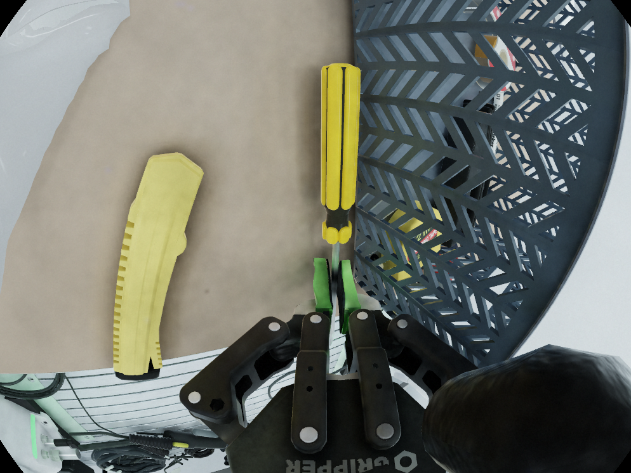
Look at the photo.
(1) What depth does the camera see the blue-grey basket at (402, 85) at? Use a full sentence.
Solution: The camera sees the blue-grey basket at (402, 85) at a depth of 13.9 centimeters.
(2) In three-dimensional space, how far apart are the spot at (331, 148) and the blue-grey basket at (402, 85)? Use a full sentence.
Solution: A straight line from the spot at (331, 148) to the blue-grey basket at (402, 85) would be 8.3 centimeters long.
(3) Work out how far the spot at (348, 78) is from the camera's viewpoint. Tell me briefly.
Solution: The spot at (348, 78) sits 9.0 centimeters from the camera.
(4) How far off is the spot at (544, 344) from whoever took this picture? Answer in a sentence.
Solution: The distance between the camera and the spot at (544, 344) comes out to 106.8 centimeters.
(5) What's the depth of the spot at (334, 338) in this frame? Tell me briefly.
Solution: The spot at (334, 338) sits 49.3 centimeters from the camera.
